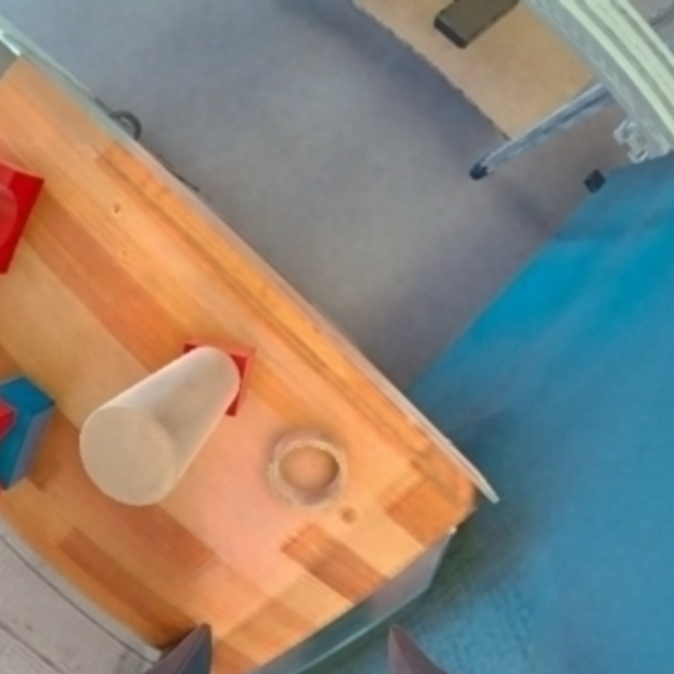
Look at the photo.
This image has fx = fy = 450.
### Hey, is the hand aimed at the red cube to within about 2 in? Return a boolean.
False

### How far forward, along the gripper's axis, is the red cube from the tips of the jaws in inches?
Approximately 2.3 in

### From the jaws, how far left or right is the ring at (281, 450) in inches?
Left: 0.4 in

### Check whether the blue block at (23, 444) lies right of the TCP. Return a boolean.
False

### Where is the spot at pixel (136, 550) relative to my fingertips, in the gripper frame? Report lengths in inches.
Left: 4.2 in, then down: 0.6 in, then forward: 5.1 in

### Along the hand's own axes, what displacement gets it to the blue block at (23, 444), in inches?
Left: 6.1 in, then up: 2.1 in, then forward: 3.3 in

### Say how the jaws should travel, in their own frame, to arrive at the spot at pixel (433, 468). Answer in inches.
Right: 2.8 in, then up: 1.7 in, then forward: 4.2 in

